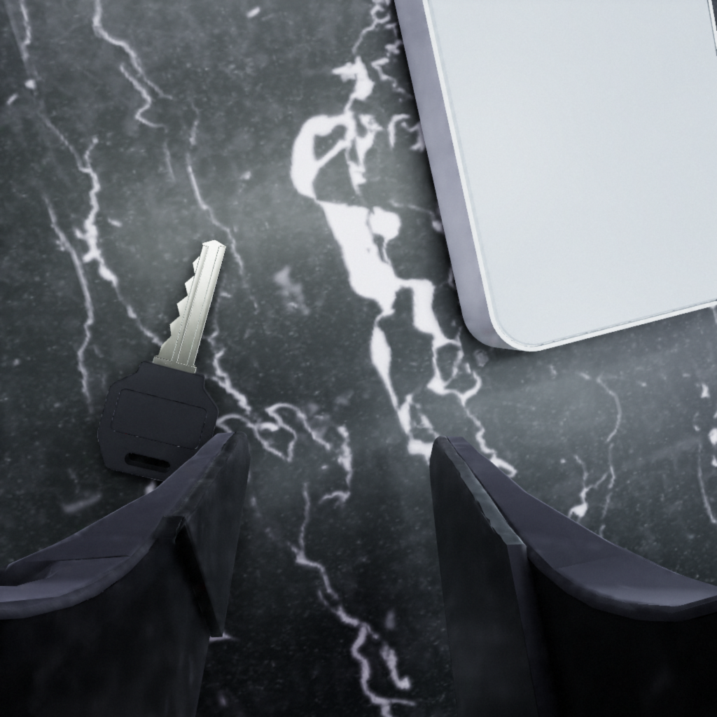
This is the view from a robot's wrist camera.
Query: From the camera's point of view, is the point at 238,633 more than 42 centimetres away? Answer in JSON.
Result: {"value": false}
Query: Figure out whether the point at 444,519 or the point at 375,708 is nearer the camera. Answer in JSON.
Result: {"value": "point at 444,519"}
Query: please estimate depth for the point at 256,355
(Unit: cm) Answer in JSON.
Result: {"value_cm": 17.3}
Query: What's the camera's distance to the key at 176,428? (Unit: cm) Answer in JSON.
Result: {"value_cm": 16.5}
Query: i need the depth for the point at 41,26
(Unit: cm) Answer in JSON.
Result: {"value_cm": 16.0}
